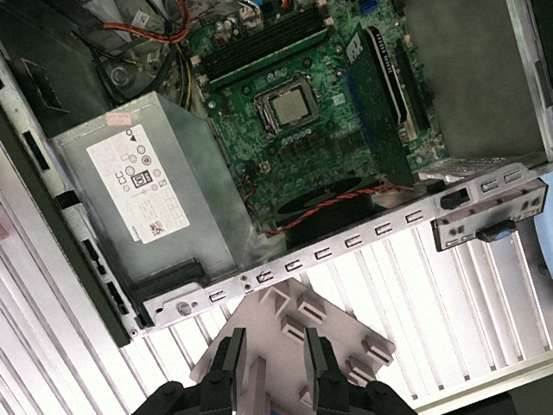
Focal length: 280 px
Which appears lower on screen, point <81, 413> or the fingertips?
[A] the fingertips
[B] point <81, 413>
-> B
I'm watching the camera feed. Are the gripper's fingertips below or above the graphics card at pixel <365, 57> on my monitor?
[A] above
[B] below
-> B
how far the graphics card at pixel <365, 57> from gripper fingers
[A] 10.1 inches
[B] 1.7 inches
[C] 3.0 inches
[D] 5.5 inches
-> A
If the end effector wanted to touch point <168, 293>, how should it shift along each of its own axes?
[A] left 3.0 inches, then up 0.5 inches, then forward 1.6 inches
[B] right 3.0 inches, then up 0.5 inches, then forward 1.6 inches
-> A
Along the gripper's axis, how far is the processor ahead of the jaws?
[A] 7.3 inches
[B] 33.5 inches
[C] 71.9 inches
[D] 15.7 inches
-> A
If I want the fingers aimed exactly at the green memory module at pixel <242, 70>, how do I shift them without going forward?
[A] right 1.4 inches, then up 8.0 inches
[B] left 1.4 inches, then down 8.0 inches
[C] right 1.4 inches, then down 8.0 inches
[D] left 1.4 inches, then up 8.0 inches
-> D
